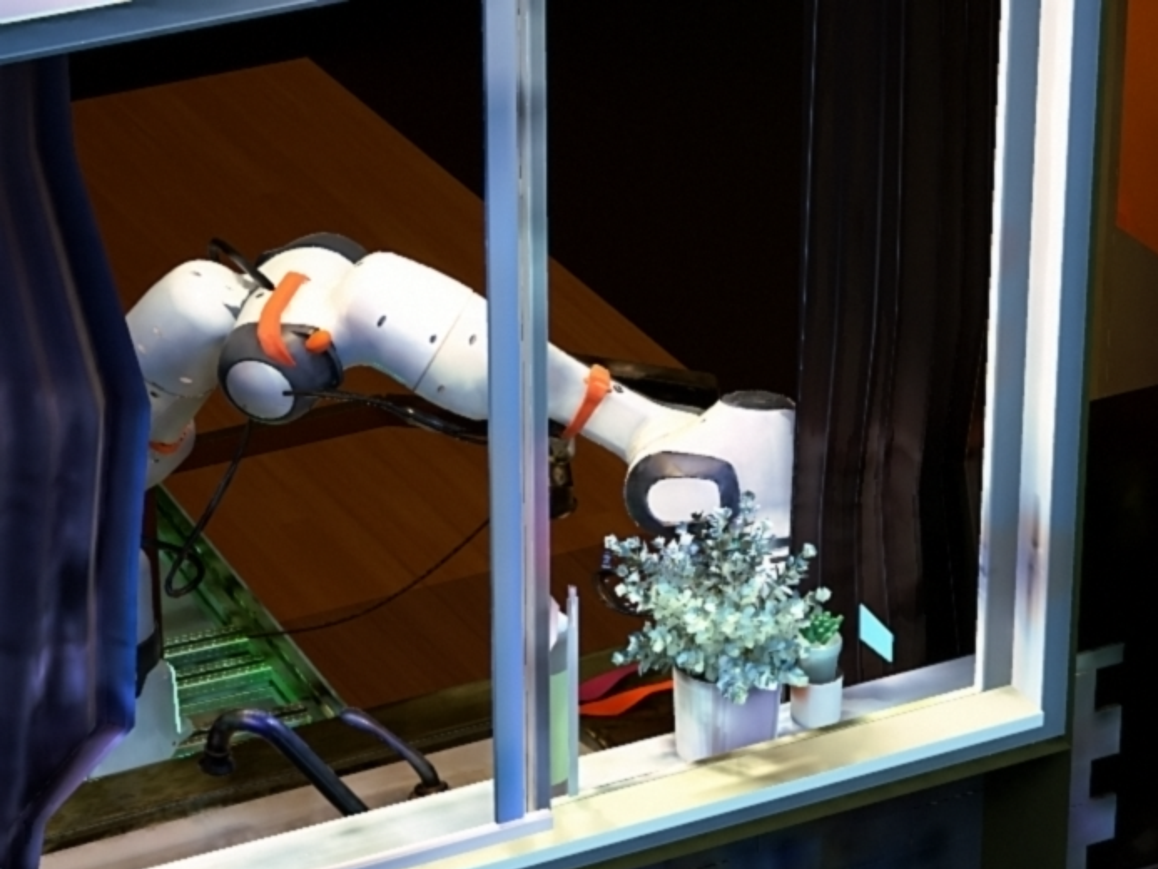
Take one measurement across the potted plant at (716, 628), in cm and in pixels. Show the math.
Physical size: about 20.3 cm
Edges: (615, 662), (830, 591)
Apparent size = sqrt((830 - 615)^2 + (662 - 591)^2) = 226 px
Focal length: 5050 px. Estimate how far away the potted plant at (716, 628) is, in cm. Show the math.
Depth = focal length * physical size / apparent size = 5050 * 20.3 / 226 = 453.6 cm
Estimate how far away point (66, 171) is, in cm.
407.4
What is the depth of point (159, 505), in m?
5.718
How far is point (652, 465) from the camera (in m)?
4.775
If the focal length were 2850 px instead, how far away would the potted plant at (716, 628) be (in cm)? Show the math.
Depth = focal length * physical size / apparent size = 2850 * 20.3 / 226 = 256.0 cm
